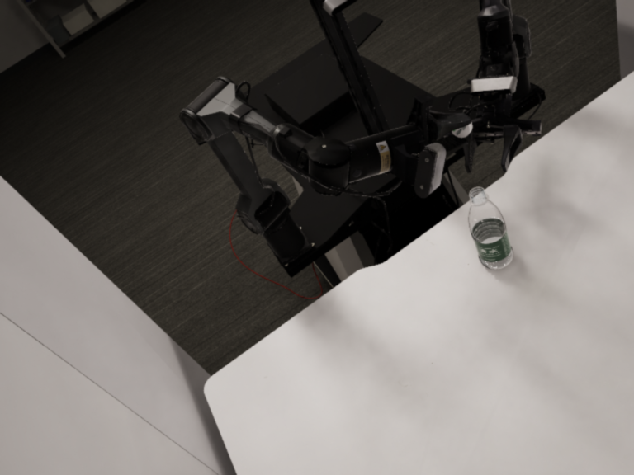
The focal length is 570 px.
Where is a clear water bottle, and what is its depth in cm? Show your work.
Location: (489, 233)
Edges: (471, 233), (505, 222)
Span in pixels = √((505 - 471)² + (233 - 222)²) = 36 px
Physical span ≈ 5.9 cm
Depth = focal length · physical span / span in pixels = 570 · 5.9 / 36 = 93.4 cm
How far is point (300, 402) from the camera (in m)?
1.032
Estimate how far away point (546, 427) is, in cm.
83.4
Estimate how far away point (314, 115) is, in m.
1.485
